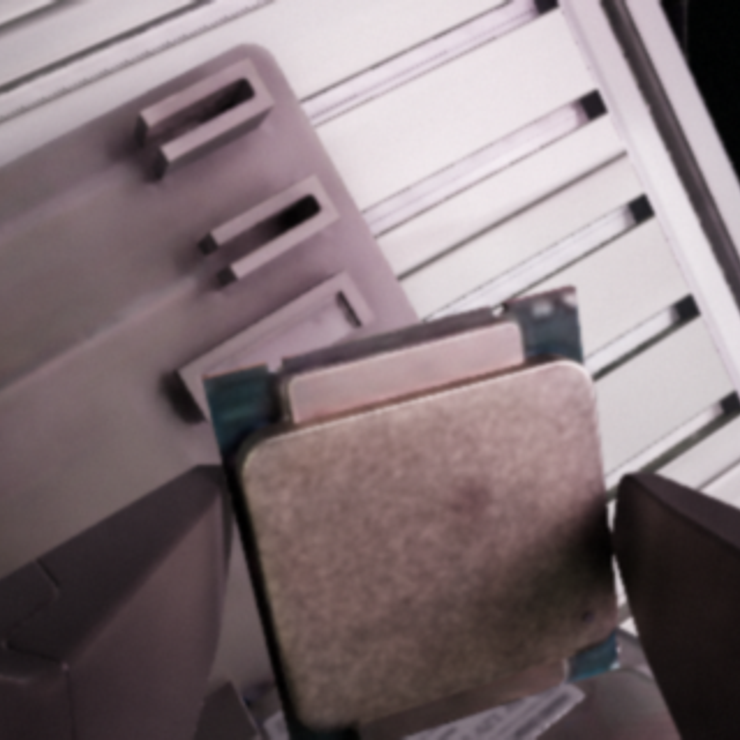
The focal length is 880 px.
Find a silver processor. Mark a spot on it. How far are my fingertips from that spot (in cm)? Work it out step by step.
Where the fingertips would meet: at (418, 510), depth ≈ 10.9 cm
Silver processor: at (419, 570), depth ≈ 10.2 cm
Ahead = object depth - fingertip depth = 10.2 - 10.9 = -0.7 cm
Right of the fingertips ≈ -0.1 cm
Down from the fingertips ≈ 0.6 cm
Distance = √(ahead² + right² + down²) = √((-0.7)² + (-0.1)² + 0.6²) = 0.9 cm
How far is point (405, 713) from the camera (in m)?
0.109
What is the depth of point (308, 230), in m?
0.244
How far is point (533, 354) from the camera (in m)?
0.103
